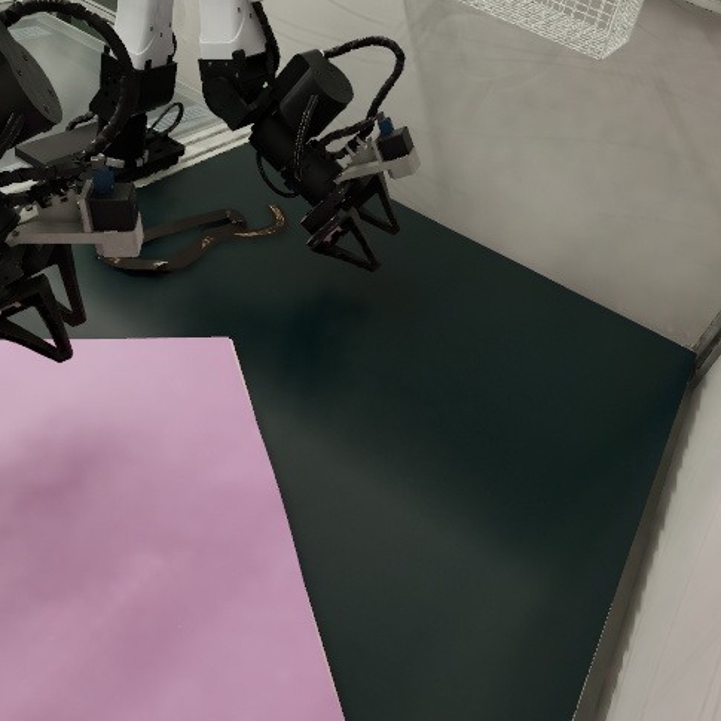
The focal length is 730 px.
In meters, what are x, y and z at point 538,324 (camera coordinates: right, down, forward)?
(0.229, -0.046, 0.966)

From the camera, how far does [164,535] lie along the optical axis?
575mm

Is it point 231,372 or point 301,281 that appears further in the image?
point 301,281

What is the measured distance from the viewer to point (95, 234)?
510 mm

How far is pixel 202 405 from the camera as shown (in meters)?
0.690

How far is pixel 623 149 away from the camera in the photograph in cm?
97.8

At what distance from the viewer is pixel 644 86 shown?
0.932 meters

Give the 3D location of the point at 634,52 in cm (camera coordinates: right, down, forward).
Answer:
(33.4, -37.7, 91.9)

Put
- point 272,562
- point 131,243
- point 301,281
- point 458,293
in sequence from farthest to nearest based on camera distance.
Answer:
point 458,293 > point 301,281 > point 272,562 > point 131,243

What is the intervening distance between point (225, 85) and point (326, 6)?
1.245 ft

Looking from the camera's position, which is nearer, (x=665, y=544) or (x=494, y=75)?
(x=665, y=544)

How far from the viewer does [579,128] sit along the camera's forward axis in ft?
3.255

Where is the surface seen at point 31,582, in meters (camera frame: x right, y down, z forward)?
(-0.236, 0.159, 0.516)

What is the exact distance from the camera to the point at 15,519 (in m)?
0.548

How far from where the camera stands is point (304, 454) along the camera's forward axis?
2.248 feet

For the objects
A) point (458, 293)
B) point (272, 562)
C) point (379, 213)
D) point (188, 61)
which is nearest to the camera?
point (272, 562)

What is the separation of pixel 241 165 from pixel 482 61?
0.366 meters

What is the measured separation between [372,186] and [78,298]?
41.9 centimetres

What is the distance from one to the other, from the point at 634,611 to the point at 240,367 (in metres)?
0.442

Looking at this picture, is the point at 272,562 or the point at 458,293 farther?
the point at 458,293

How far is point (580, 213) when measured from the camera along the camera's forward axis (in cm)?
104.6

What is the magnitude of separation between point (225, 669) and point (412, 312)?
0.508m

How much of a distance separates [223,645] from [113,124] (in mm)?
377
